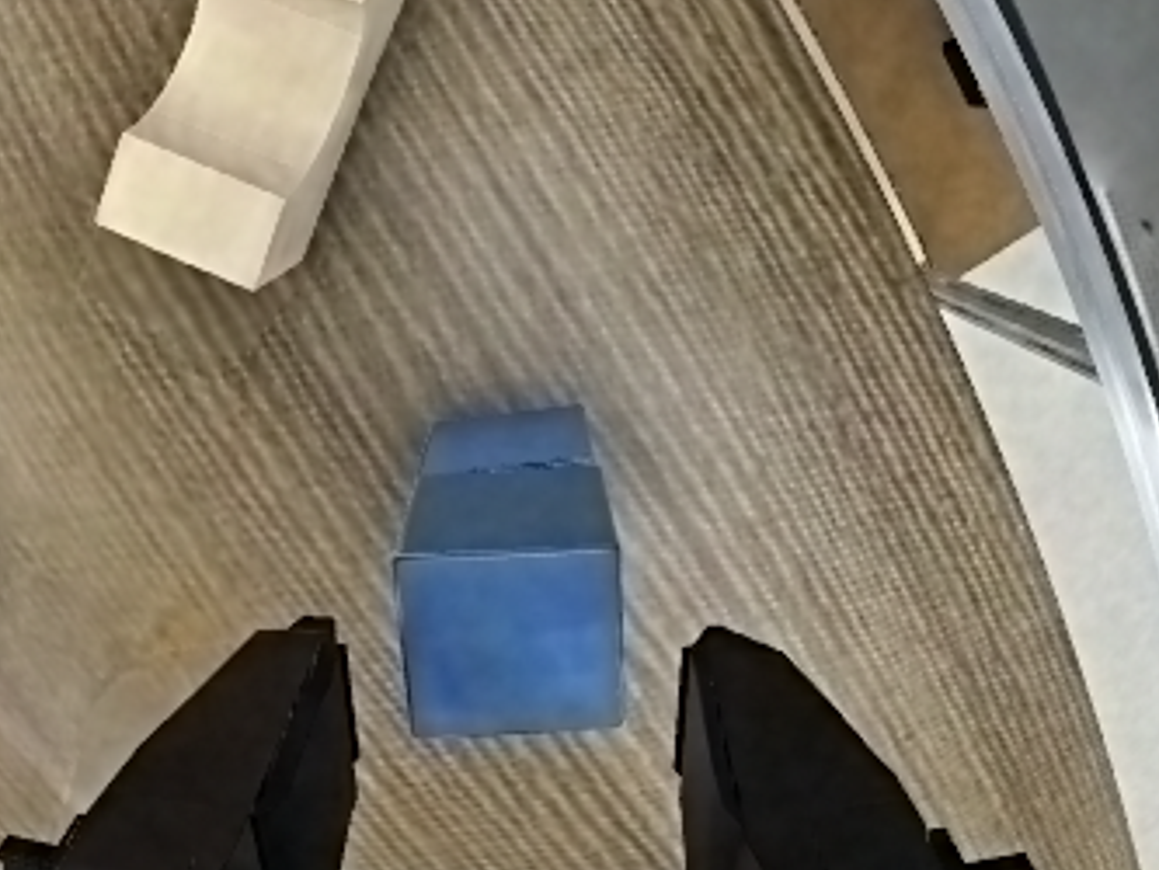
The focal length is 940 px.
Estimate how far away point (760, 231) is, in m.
0.167
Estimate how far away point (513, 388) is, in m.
0.171
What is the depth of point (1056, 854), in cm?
20.3
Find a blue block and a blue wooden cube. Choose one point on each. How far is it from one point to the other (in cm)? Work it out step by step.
Blue block: at (530, 537), depth ≈ 11.8 cm
Blue wooden cube: at (534, 450), depth ≈ 14.9 cm
Offset across the image ≈ 0.7 cm
Depth offset = 14.9 − 11.8 = 3.1 cm
Distance = √(offset across the image² + depth offset²) = √(0.7² + 3.1²) = 3.2 cm
